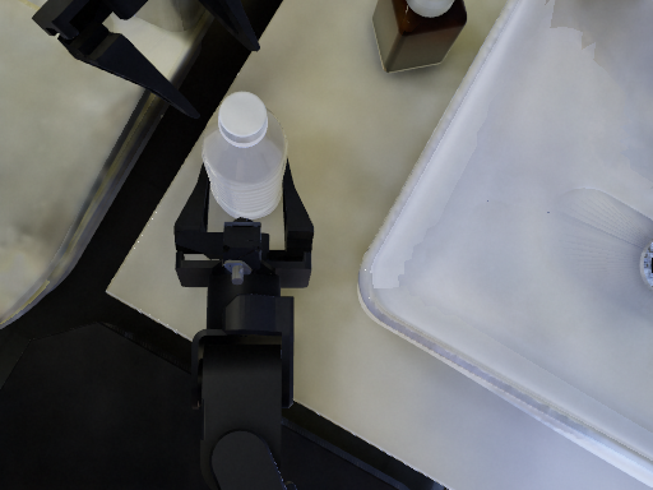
Operator: Tell me which of the brown dispenser bottle near (404, 44) and the white capped bottle near (248, 125) is more distant from the lens.
(A) the brown dispenser bottle
(B) the white capped bottle
Robot: (A)
Operator: distance the white capped bottle near (248, 125) and the brown dispenser bottle near (404, 44)
(A) 0.462 m
(B) 0.226 m
Robot: (B)
Operator: What is the distance between pixel (272, 366) and pixel (633, 387), measured point to point?
(A) 0.636 m
(B) 0.321 m
Robot: (B)
Operator: Range to pixel (300, 379)?
(A) 0.477 m
(B) 0.750 m
(C) 0.303 m
Robot: (B)
Operator: Is pixel (272, 366) nearer the camera than pixel (205, 40) is?
(A) Yes
(B) No
Robot: (A)
Operator: How far is pixel (587, 155) from where the picture was taken?
(A) 0.390 m
(B) 0.764 m
Robot: (B)
Operator: how far apart pixel (596, 207) and pixel (587, 155)
(A) 0.047 m
(B) 0.072 m
Robot: (A)
